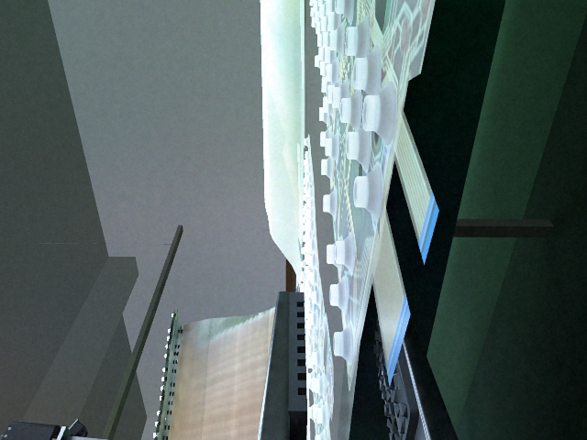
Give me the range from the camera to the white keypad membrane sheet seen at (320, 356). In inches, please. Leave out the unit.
10.4
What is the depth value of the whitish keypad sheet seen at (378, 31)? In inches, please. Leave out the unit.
4.2
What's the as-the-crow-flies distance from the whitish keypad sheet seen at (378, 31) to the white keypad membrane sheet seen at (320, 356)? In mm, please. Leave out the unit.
194
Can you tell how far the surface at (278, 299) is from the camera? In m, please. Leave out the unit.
0.132
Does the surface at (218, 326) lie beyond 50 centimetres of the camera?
yes
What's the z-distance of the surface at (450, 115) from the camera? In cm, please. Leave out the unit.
13.1
